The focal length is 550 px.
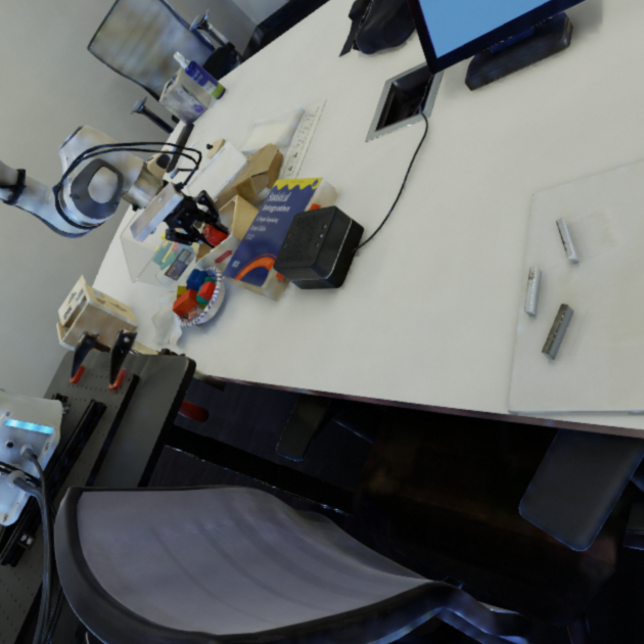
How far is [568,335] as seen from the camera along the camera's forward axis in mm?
592

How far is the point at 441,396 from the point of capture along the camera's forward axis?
2.240ft

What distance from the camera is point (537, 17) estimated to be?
0.790 metres

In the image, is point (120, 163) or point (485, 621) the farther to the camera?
point (120, 163)

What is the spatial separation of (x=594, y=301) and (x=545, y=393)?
0.370 ft

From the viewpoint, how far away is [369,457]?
110.7cm

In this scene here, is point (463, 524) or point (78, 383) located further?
point (78, 383)

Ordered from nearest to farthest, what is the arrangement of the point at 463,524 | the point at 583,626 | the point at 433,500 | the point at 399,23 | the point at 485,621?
1. the point at 485,621
2. the point at 463,524
3. the point at 433,500
4. the point at 583,626
5. the point at 399,23

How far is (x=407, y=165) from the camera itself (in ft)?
3.125

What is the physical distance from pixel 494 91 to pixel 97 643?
98.83 inches

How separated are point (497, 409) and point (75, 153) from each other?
851 millimetres

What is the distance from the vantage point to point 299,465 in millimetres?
1919

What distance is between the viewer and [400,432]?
1073 mm

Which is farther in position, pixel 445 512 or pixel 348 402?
pixel 348 402

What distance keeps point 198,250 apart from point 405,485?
0.684 metres

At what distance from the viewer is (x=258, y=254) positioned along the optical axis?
1.086 meters

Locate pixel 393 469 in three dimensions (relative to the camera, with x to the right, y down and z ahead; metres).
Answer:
(0.134, 0.278, 1.038)

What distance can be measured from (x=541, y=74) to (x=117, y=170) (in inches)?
29.35

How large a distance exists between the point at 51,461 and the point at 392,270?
0.731 m

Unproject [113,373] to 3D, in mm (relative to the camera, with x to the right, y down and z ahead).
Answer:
(-369, 92, 980)

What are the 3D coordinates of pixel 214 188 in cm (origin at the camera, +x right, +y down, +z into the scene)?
(-27.1, -33.5, 138.8)

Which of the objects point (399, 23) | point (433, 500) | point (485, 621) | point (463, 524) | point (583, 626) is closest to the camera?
point (485, 621)

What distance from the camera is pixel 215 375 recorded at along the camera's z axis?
108.7cm
